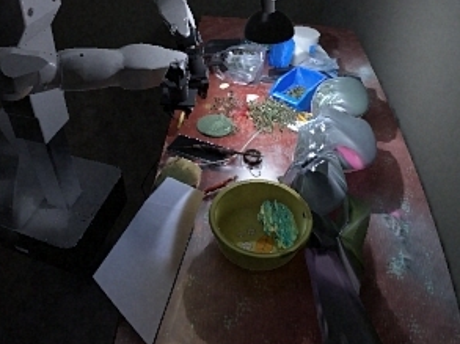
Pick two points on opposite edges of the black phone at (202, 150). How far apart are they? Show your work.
Real size ≈ 16.6 cm
Opposite edges: (172, 141), (225, 158)
Size in the image = √((225 − 172)² + (158 − 141)²) = 56 px
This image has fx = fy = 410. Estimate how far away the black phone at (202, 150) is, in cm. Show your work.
Distance = focal length × real size / size in the image = 410 × 16.6 / 56 = 121.5 cm
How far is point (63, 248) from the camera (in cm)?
151.7
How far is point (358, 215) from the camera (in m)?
0.836
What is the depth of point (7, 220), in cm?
153.9
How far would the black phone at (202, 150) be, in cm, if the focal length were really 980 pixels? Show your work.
Distance = focal length × real size / size in the image = 980 × 16.6 / 56 = 290.5 cm
